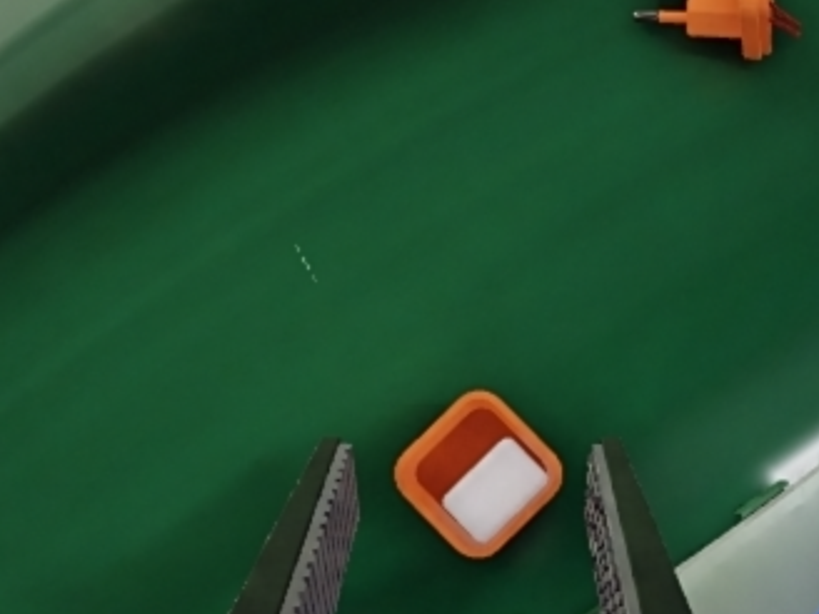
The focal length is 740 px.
Give me the width of the small orange box seen at 480,495, please. Use cm. The small orange box seen at 480,495 measures 3.2 cm across.
What is the distance between the camera and the small orange box seen at 480,495 in cm? Relative to the camera, the small orange box seen at 480,495 sits at a depth of 17.9 cm.
